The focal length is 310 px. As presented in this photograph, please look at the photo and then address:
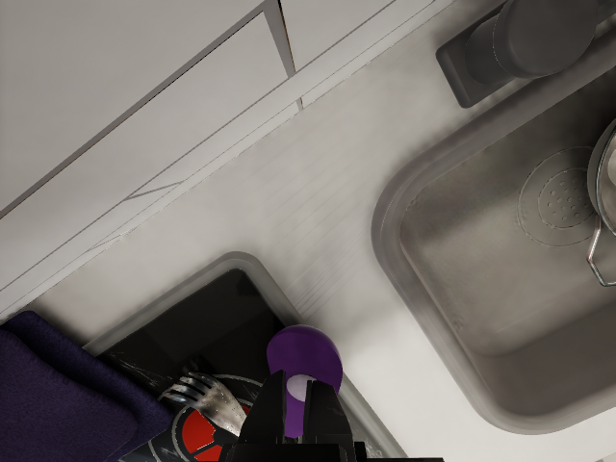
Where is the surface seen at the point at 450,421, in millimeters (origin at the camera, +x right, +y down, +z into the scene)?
(85, 113, 184)

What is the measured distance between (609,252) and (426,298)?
157 mm

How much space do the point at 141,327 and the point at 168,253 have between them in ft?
0.144

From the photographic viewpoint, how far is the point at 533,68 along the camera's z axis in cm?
9.7

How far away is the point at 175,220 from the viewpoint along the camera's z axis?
15.1cm

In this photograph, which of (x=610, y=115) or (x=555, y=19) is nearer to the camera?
(x=555, y=19)

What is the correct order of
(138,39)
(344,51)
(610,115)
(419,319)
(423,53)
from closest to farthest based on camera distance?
(138,39) < (344,51) < (423,53) < (419,319) < (610,115)

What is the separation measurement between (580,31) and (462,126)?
0.049 metres

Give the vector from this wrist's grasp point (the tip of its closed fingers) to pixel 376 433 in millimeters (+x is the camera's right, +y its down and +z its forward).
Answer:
(45, 46, 41)

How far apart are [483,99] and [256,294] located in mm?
138

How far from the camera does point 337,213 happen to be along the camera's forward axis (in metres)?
0.149

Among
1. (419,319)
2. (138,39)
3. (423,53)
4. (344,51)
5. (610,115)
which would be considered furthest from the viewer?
(610,115)

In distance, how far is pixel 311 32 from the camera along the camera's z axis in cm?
4.7

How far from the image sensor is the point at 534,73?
98 millimetres

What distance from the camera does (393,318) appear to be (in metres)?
0.165

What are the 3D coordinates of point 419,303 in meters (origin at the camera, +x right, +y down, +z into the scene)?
(0.055, 0.036, 0.154)

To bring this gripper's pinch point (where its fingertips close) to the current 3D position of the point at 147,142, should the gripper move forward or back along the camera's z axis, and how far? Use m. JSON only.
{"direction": "back", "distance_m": 0.094}

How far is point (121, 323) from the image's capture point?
0.538 feet

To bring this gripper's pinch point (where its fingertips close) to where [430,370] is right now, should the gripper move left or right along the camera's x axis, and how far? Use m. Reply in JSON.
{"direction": "right", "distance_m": 0.073}

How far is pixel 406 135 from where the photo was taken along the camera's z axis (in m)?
0.139

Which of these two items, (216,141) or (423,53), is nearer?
(216,141)

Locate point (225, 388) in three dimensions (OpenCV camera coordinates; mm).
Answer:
(-46, 87, 172)

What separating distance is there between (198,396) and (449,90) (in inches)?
7.82

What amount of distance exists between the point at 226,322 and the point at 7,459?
15.3 cm

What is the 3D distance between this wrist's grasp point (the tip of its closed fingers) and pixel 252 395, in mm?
48

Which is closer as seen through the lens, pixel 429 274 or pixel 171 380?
pixel 171 380

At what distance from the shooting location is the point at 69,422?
16.9 cm
